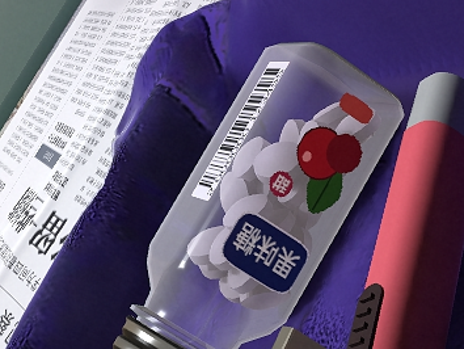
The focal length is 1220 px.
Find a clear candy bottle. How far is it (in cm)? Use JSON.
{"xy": [299, 197], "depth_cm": 26.7}
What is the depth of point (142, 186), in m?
0.332
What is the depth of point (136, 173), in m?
0.333
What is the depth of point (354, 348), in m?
0.212
